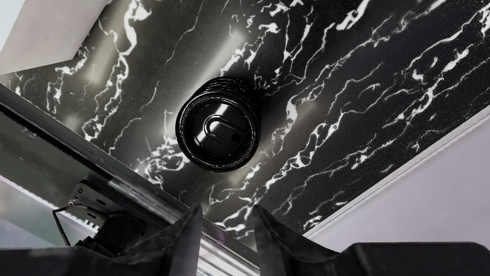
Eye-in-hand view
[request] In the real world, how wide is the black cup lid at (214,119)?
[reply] 0.092 metres.
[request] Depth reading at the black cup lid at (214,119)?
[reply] 0.259 metres.
